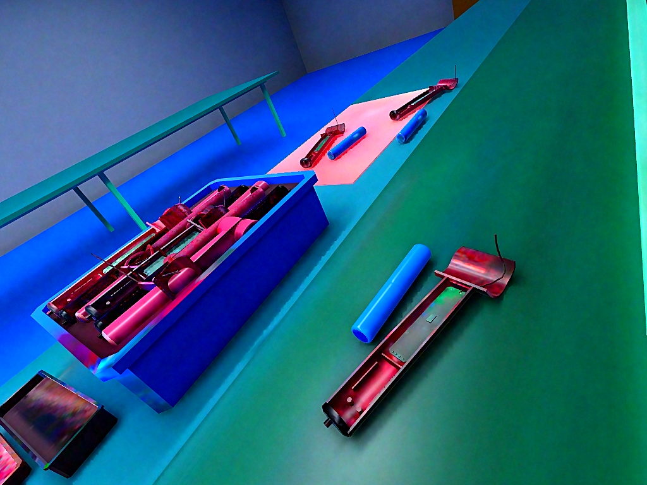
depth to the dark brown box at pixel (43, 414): 16 inches.
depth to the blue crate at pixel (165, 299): 16 inches.
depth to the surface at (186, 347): 15 inches.
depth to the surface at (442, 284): 14 inches.
